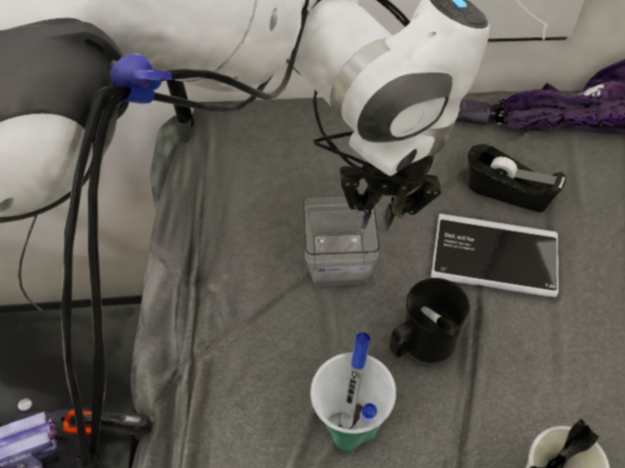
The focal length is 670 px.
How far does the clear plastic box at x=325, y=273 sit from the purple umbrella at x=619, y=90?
62.7 cm
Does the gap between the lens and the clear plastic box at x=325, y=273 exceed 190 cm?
no
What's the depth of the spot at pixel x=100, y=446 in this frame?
86.3 cm
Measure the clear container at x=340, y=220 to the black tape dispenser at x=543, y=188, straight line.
33.2 cm
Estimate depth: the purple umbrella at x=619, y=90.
112.3 cm
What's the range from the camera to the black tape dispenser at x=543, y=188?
103.3 cm
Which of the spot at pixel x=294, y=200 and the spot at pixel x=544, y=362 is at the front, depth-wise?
the spot at pixel x=544, y=362
